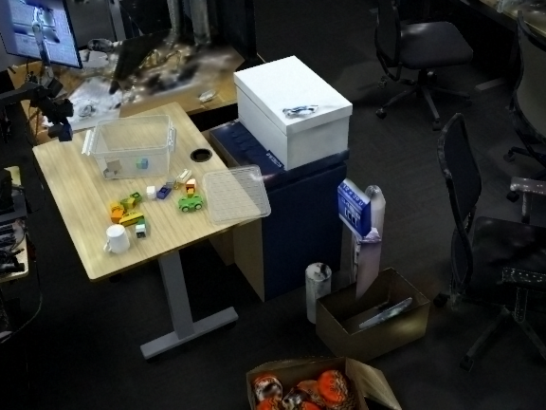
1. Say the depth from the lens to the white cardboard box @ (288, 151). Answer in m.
2.88 meters
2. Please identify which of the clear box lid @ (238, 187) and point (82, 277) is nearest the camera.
the clear box lid @ (238, 187)
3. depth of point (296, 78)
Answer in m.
3.07 meters
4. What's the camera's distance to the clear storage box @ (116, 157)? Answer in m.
2.72 meters
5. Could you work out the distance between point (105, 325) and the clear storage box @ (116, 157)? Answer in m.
1.00 meters
